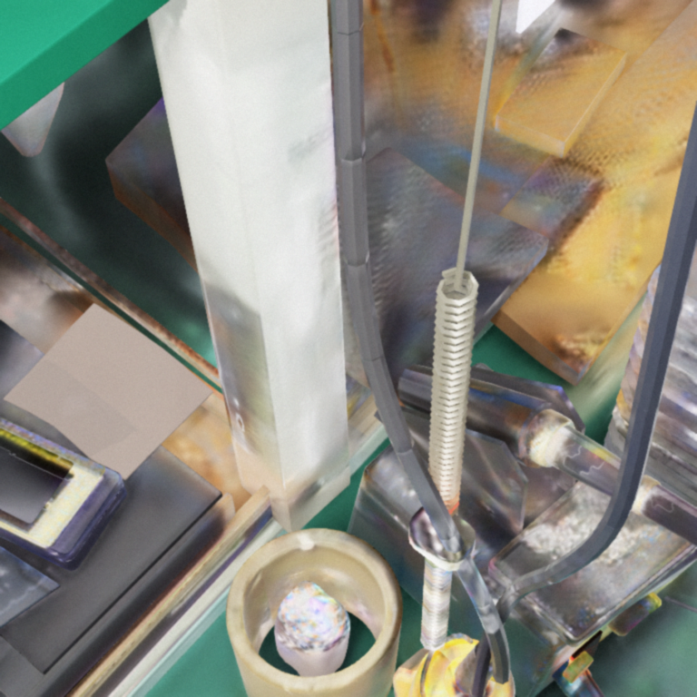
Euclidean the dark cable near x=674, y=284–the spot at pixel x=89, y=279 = 678 millimeters.
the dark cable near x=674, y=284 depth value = 263 millimeters.
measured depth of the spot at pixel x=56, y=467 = 772 millimeters.
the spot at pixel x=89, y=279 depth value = 898 millimeters.
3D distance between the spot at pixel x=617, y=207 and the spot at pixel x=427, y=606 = 532 millimeters.
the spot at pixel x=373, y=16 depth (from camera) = 1035 millimeters.
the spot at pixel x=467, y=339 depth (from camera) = 332 millimeters.
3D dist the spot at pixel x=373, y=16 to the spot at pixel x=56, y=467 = 457 millimeters.
